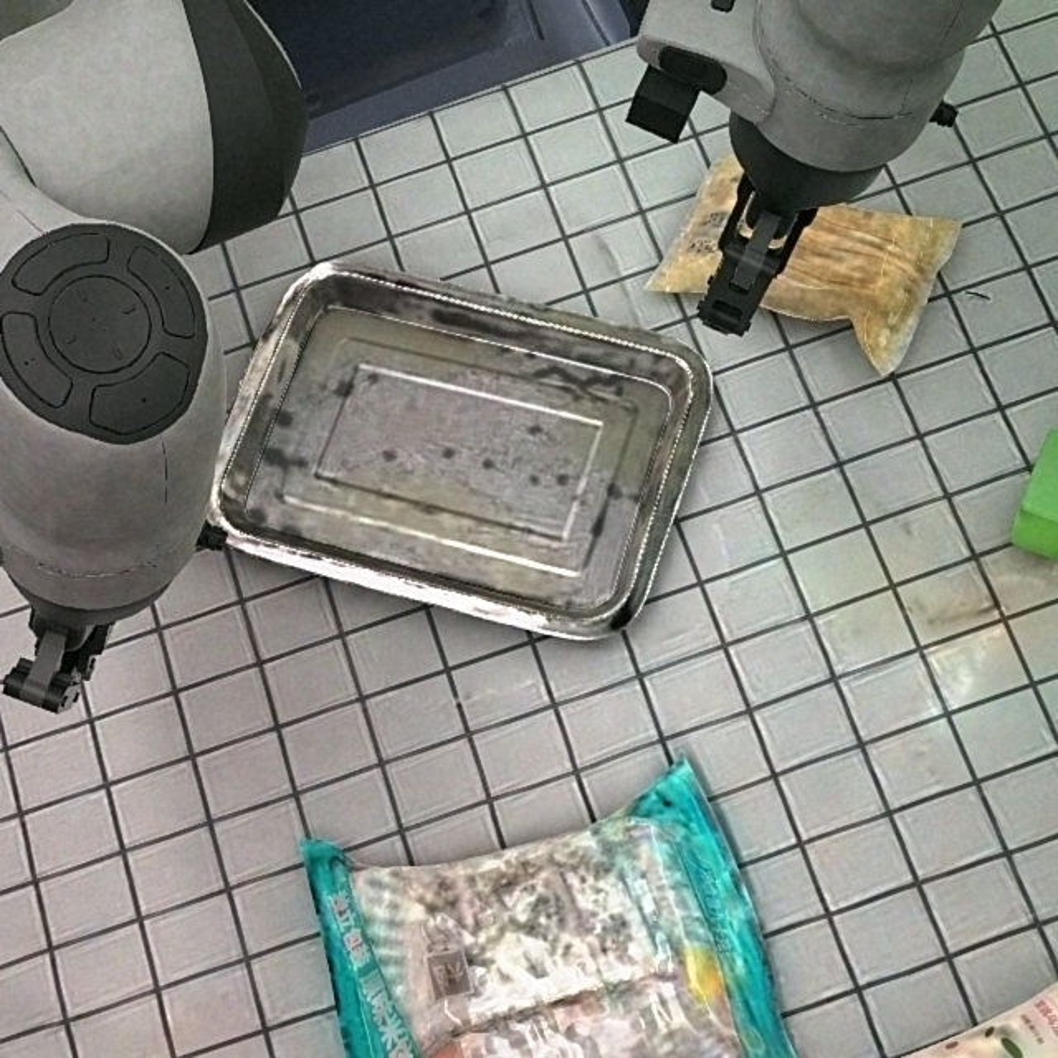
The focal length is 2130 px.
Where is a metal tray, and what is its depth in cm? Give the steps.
Position in the image: (475, 433)
Endpoints: (236, 392), (679, 502)
Apparent size = √((679 - 236)² + (502 - 392)²) = 456 px
Actual size ≈ 25.7 cm
Depth = focal length · actual size / apparent size = 2130 · 25.7 / 456 = 120.0 cm
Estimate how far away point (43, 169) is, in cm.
71.8
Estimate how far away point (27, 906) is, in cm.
110.4
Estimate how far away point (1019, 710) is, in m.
1.096
